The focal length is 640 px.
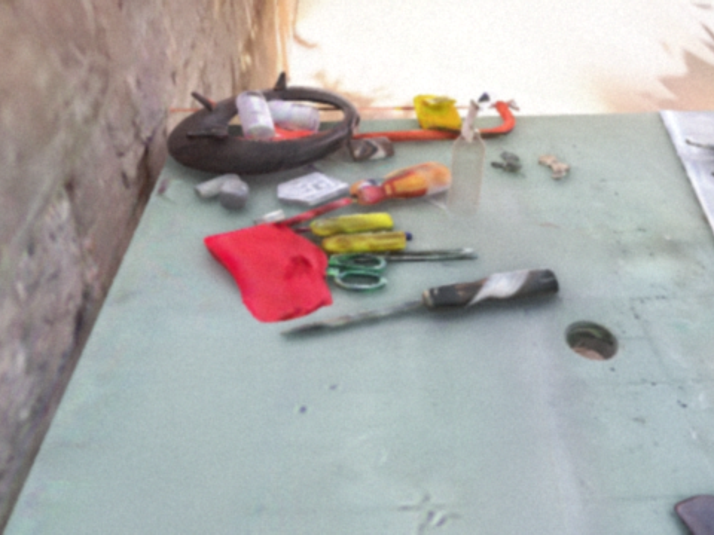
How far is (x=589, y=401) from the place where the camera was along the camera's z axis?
47.3 cm

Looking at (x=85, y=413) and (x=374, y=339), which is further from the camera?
(x=374, y=339)

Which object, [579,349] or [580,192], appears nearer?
[580,192]

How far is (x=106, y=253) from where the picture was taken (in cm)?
61.9

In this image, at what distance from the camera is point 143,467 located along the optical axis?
0.441 meters

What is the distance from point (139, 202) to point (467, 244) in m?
0.365

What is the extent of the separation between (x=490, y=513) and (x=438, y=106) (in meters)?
0.535

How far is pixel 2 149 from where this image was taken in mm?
440

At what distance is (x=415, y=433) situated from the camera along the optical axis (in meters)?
0.455

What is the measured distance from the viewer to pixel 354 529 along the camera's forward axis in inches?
15.78

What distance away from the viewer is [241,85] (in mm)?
1499

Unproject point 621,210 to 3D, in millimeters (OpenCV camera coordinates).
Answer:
(276, -60, 661)

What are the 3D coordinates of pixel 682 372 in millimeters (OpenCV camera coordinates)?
(254, 82, 492)

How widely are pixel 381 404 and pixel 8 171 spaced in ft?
1.006

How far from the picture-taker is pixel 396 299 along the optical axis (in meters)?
0.563

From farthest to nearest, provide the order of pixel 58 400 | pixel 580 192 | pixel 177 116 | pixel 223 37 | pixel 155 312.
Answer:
pixel 223 37
pixel 177 116
pixel 580 192
pixel 155 312
pixel 58 400

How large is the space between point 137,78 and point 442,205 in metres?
0.370
